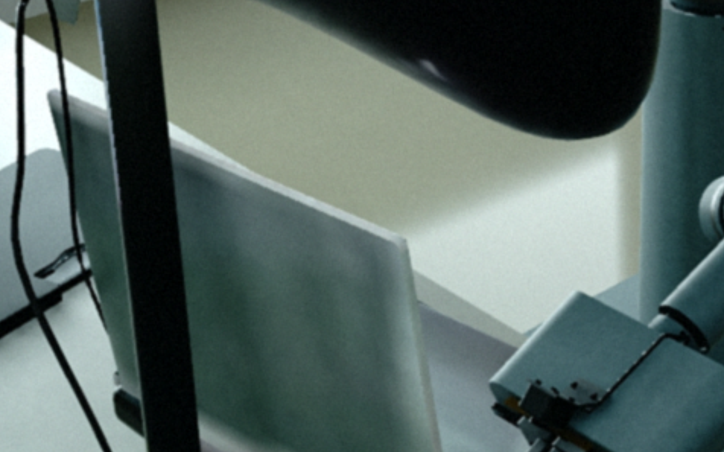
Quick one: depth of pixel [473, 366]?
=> About 1.55 m.
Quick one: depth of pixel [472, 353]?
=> About 1.57 m.
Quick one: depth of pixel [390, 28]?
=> About 1.22 m.
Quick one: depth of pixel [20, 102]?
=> About 1.42 m.
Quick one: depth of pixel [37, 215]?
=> About 2.09 m.
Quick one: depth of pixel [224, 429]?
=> About 1.45 m.
